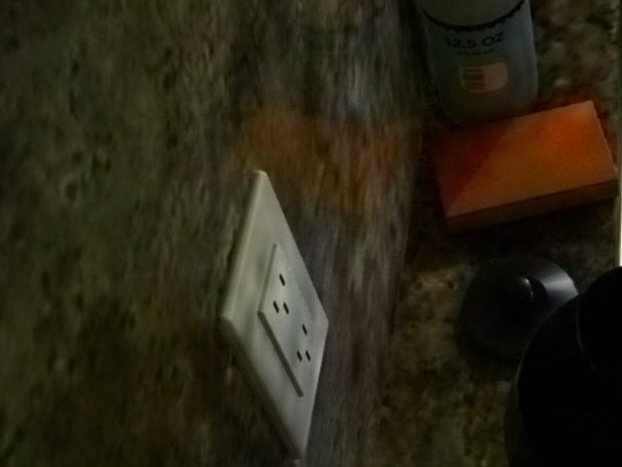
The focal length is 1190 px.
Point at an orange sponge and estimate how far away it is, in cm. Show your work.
Location: (570, 151)
Opposite edges: (438, 186), (608, 147)
Apparent size = √((608 − 438)² + (186 − 147)²) = 174 px
Actual size ≈ 10.9 cm
Depth = focal length × actual size / apparent size = 1190 × 10.9 / 174 = 74.5 cm
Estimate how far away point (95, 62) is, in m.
0.33
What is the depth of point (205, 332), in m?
0.41
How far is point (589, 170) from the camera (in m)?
0.73
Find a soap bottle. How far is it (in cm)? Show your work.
Location: (488, 27)
Opposite edges: (426, 40), (531, 20)
Apparent size = √((531 − 426)² + (40 − 20)²) = 107 px
Actual size ≈ 6.6 cm
Depth = focal length × actual size / apparent size = 1190 × 6.6 / 107 = 73.4 cm
